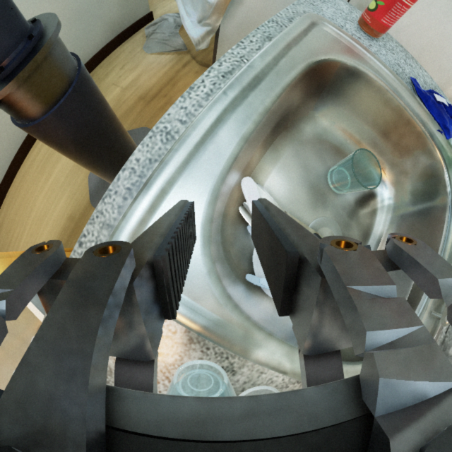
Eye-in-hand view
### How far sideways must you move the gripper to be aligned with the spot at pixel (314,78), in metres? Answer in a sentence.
The lateral offset of the spot at pixel (314,78) from the gripper fingertips is 0.148 m to the right.

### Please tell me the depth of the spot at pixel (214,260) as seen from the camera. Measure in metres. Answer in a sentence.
The spot at pixel (214,260) has a depth from the camera of 0.212 m.

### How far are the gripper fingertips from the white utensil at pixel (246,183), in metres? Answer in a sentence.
The straight-line distance between the gripper tips and the white utensil at pixel (246,183) is 0.245 m.

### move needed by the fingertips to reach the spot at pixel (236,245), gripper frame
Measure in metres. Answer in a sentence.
I can touch the spot at pixel (236,245) with my fingertips by moving 0.024 m to the right, 0.111 m down and 0.226 m forward.

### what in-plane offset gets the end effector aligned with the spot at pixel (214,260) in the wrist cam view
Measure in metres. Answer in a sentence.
To aim the arm at the spot at pixel (214,260), jog it 0.008 m to the left and 0.066 m down.

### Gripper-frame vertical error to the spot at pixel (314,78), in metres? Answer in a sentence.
On the wrist cam picture, the spot at pixel (314,78) is away from where the fingers aim, vertically, by 0.167 m up.

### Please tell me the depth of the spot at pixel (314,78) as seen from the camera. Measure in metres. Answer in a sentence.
In this image, the depth of the spot at pixel (314,78) is roughly 0.279 m.

